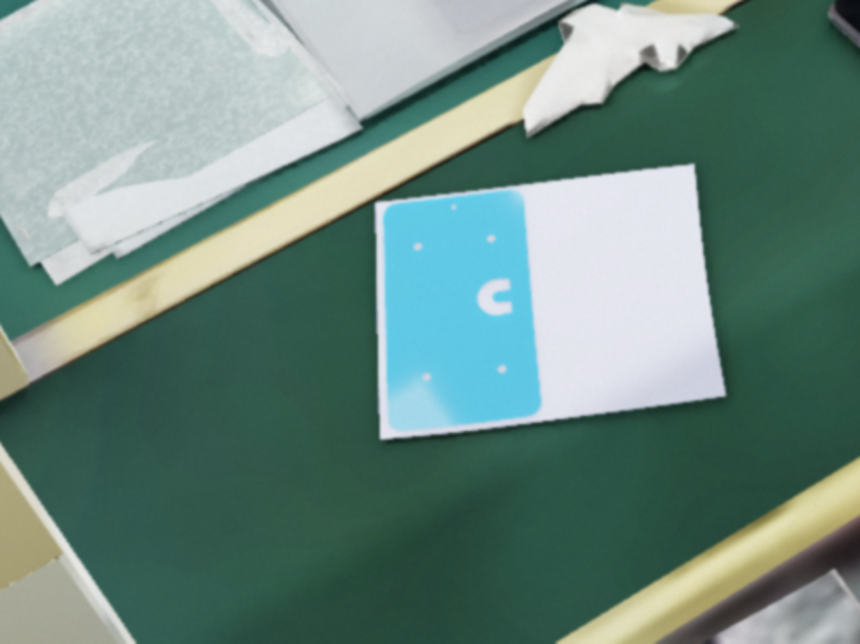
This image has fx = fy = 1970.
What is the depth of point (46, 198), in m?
1.527
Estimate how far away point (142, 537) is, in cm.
137.3
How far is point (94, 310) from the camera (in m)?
1.475
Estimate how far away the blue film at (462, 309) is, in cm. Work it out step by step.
True span ≈ 11.0 cm
Opposite edges: (385, 316), (532, 303)
Span in pixels = sqrt((532 - 385)^2 + (316 - 303)^2) = 148 px
Distance = focal length * true span / span in pixels = 1970 * 11.0 / 148 = 146.4 cm
